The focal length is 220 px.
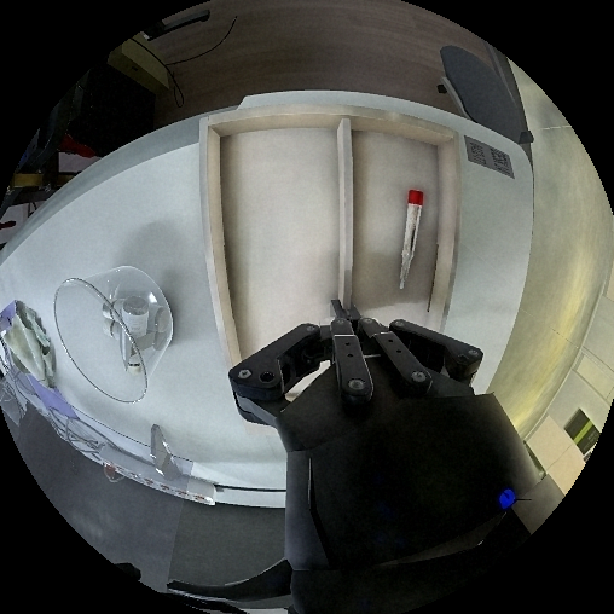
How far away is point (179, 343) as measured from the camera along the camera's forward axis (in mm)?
199

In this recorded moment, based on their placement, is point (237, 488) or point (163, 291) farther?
point (237, 488)

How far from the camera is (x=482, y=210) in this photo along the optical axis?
156 mm

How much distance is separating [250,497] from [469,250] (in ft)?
2.046

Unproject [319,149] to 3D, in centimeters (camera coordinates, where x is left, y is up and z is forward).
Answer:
(-0.9, 11.2, 13.0)

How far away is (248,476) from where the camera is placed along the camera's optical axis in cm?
32.3

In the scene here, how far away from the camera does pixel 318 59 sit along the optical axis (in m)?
0.517

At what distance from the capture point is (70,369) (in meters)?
0.217

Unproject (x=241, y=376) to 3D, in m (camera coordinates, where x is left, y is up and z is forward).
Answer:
(0.027, -0.028, 0.085)

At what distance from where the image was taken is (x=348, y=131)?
104 mm

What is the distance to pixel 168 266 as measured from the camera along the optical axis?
168 mm

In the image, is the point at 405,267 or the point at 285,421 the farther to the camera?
the point at 405,267

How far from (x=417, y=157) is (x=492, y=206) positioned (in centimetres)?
10.7

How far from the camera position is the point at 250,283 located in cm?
16.8

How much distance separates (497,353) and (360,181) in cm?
29.7

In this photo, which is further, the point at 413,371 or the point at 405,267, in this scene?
the point at 405,267

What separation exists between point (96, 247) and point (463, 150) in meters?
0.378
